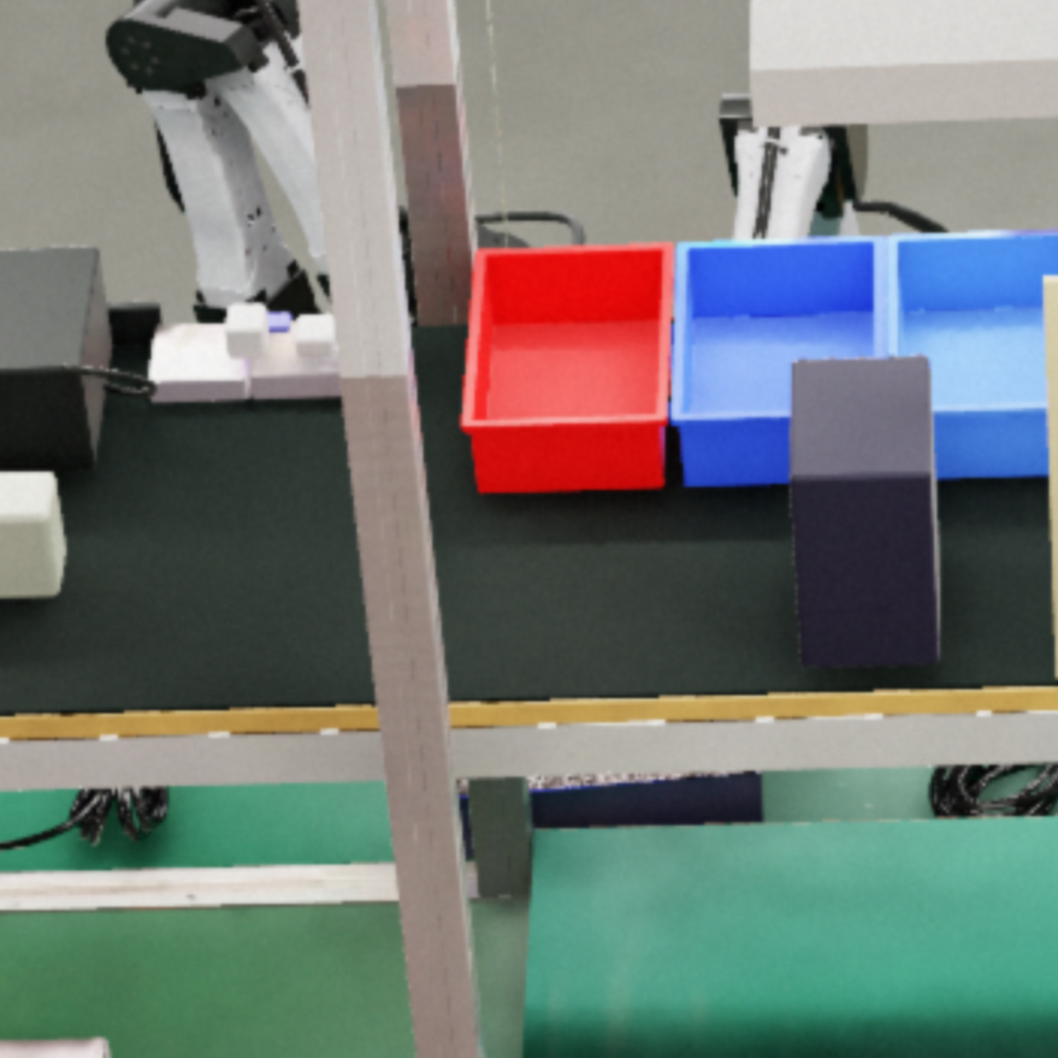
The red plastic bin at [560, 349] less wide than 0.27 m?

yes

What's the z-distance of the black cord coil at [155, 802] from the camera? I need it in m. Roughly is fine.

~4.9 m

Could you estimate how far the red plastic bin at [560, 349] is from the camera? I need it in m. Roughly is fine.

~4.4 m

